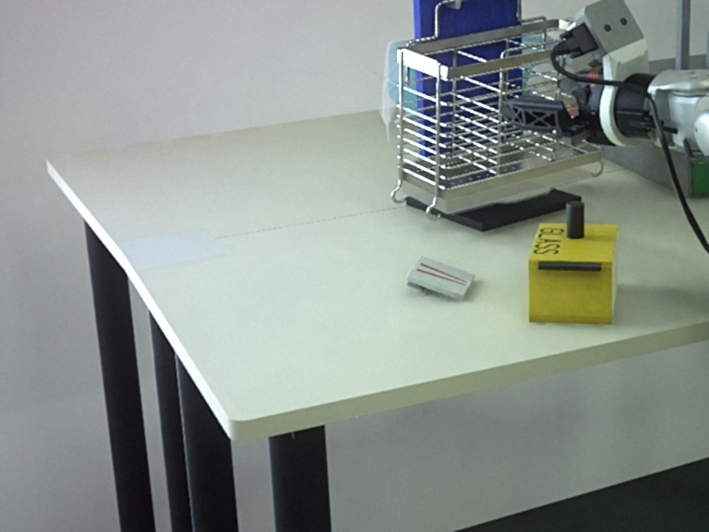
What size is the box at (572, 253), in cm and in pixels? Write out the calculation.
Real size ≈ 9.8 cm
Edge pixels: (571, 323), (574, 201)
Size in pixels = √((574 - 571)² + (323 - 201)²) = 122 px
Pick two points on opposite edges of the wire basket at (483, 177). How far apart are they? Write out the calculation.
Real size ≈ 16.4 cm
Edge pixels: (466, 35), (504, 203)
Size in pixels = √((504 - 466)² + (203 - 35)²) = 172 px
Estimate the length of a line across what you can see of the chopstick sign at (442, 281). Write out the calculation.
Real size ≈ 4.9 cm
Edge pixels: (410, 270), (467, 290)
Size in pixels = √((467 - 410)² + (290 - 270)²) = 60 px
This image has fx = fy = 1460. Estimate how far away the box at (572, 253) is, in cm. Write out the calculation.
Distance = focal length × real size / size in pixels = 1460 × 9.8 / 122 = 117.3 cm
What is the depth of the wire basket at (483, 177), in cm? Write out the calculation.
Distance = focal length × real size / size in pixels = 1460 × 16.4 / 172 = 139.2 cm
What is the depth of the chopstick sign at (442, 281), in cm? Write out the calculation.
Distance = focal length × real size / size in pixels = 1460 × 4.9 / 60 = 119.2 cm
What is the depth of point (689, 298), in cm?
117.2
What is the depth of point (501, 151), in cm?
145.4
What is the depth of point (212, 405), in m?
1.052
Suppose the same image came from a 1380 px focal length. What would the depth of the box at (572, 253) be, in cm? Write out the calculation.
Distance = focal length × real size / size in pixels = 1380 × 9.8 / 122 = 110.9 cm
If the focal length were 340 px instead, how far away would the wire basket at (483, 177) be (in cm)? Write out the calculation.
Distance = focal length × real size / size in pixels = 340 × 16.4 / 172 = 32.4 cm
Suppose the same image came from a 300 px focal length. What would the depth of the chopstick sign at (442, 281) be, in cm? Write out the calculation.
Distance = focal length × real size / size in pixels = 300 × 4.9 / 60 = 24.5 cm
